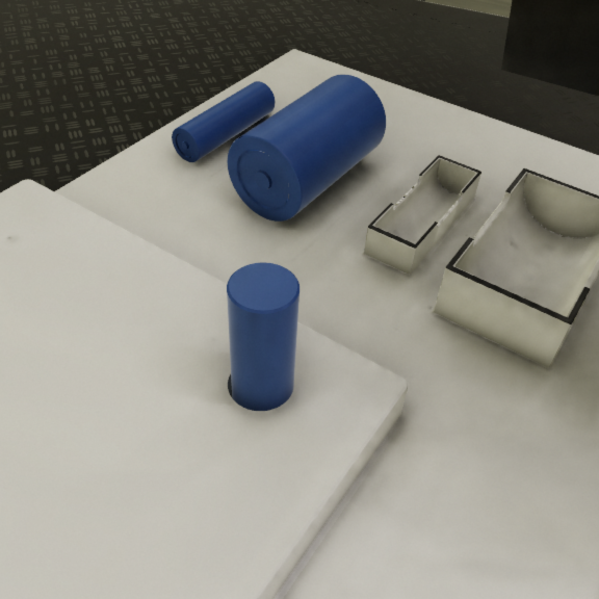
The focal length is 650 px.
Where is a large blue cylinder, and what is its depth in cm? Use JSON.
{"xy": [276, 175], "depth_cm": 22.0}
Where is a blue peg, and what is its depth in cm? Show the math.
Pixel: (275, 322)
Endpoints: (228, 336), (297, 336)
Size in pixels = 297 - 228 = 69 px
Actual size ~ 1.6 cm
Distance from the camera = focal length * actual size / size in pixels = 650 * 1.6 / 69 = 15.1 cm
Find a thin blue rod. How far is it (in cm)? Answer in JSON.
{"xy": [255, 105], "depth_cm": 27.0}
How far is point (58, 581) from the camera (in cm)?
13.0
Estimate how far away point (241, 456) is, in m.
0.152
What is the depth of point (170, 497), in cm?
14.4
